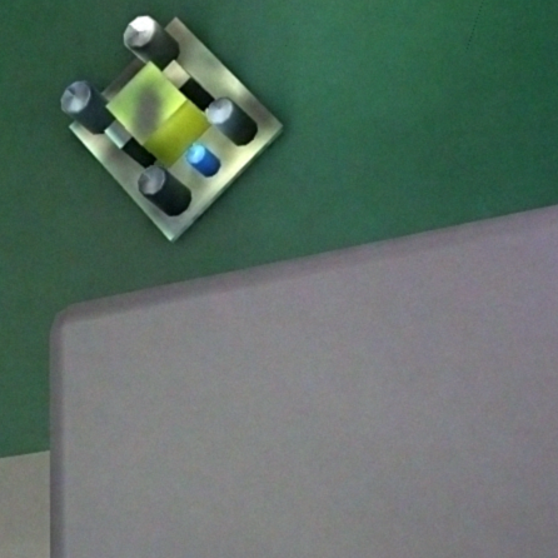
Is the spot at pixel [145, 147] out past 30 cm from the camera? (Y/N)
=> Y
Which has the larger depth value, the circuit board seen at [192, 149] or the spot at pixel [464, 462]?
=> circuit board seen at [192, 149]
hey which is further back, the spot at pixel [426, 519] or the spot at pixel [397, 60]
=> spot at pixel [397, 60]
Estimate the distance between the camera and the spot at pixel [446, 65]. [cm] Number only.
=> 56
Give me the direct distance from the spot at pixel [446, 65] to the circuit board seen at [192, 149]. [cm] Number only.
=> 7
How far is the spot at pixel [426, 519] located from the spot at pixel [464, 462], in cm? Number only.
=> 1
